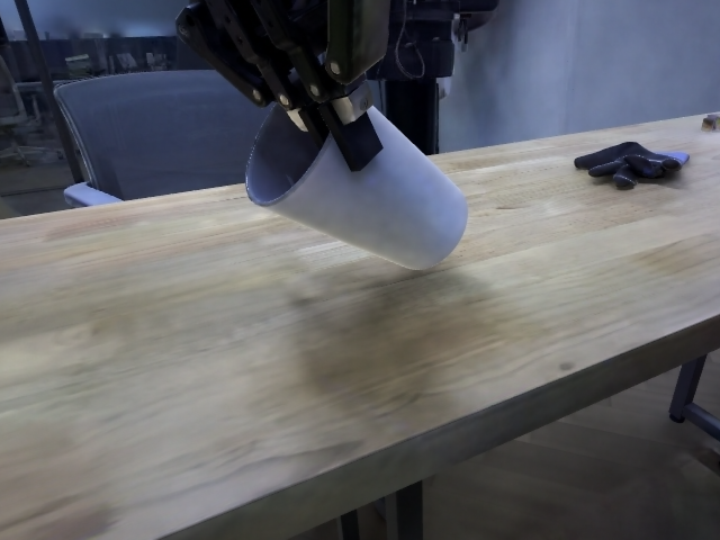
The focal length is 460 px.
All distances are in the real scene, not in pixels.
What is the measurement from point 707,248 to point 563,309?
16.9cm

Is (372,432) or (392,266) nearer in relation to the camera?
(372,432)

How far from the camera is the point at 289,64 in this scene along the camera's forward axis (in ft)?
0.71

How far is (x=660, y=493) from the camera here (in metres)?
0.91

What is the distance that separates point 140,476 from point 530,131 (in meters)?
1.91

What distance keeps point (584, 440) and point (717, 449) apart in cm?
28.0

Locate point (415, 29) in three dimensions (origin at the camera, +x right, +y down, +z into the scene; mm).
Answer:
(196, -838, 1607)

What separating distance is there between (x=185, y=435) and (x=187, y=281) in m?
0.17

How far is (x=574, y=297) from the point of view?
304 millimetres

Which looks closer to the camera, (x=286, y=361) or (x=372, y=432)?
(x=372, y=432)

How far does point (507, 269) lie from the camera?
349mm

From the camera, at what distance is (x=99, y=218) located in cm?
53.3

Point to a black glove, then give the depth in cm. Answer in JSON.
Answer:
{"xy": [626, 170], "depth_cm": 53.6}

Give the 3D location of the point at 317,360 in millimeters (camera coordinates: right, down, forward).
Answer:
(-23, 51, 261)

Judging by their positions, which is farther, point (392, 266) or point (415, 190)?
point (392, 266)

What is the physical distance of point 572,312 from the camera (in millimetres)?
288

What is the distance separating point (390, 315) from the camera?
30.0 cm

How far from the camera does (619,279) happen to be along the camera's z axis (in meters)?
0.32
